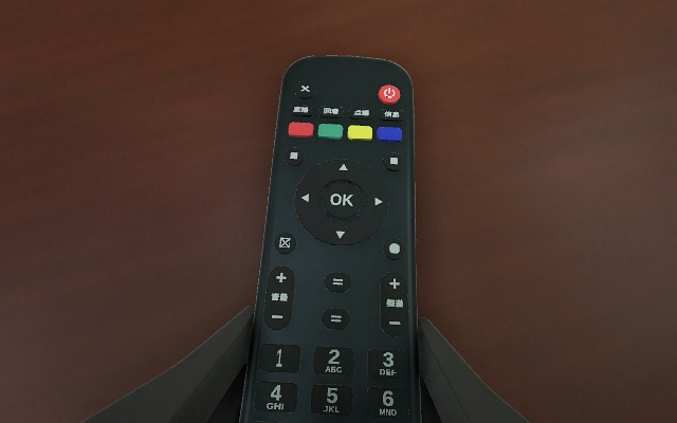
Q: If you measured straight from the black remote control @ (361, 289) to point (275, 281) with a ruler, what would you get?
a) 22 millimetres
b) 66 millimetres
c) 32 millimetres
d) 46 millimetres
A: a
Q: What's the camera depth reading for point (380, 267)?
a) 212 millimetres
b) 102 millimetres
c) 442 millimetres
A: b
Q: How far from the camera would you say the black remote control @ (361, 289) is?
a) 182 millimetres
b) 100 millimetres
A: b
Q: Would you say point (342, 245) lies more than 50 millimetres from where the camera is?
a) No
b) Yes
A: b
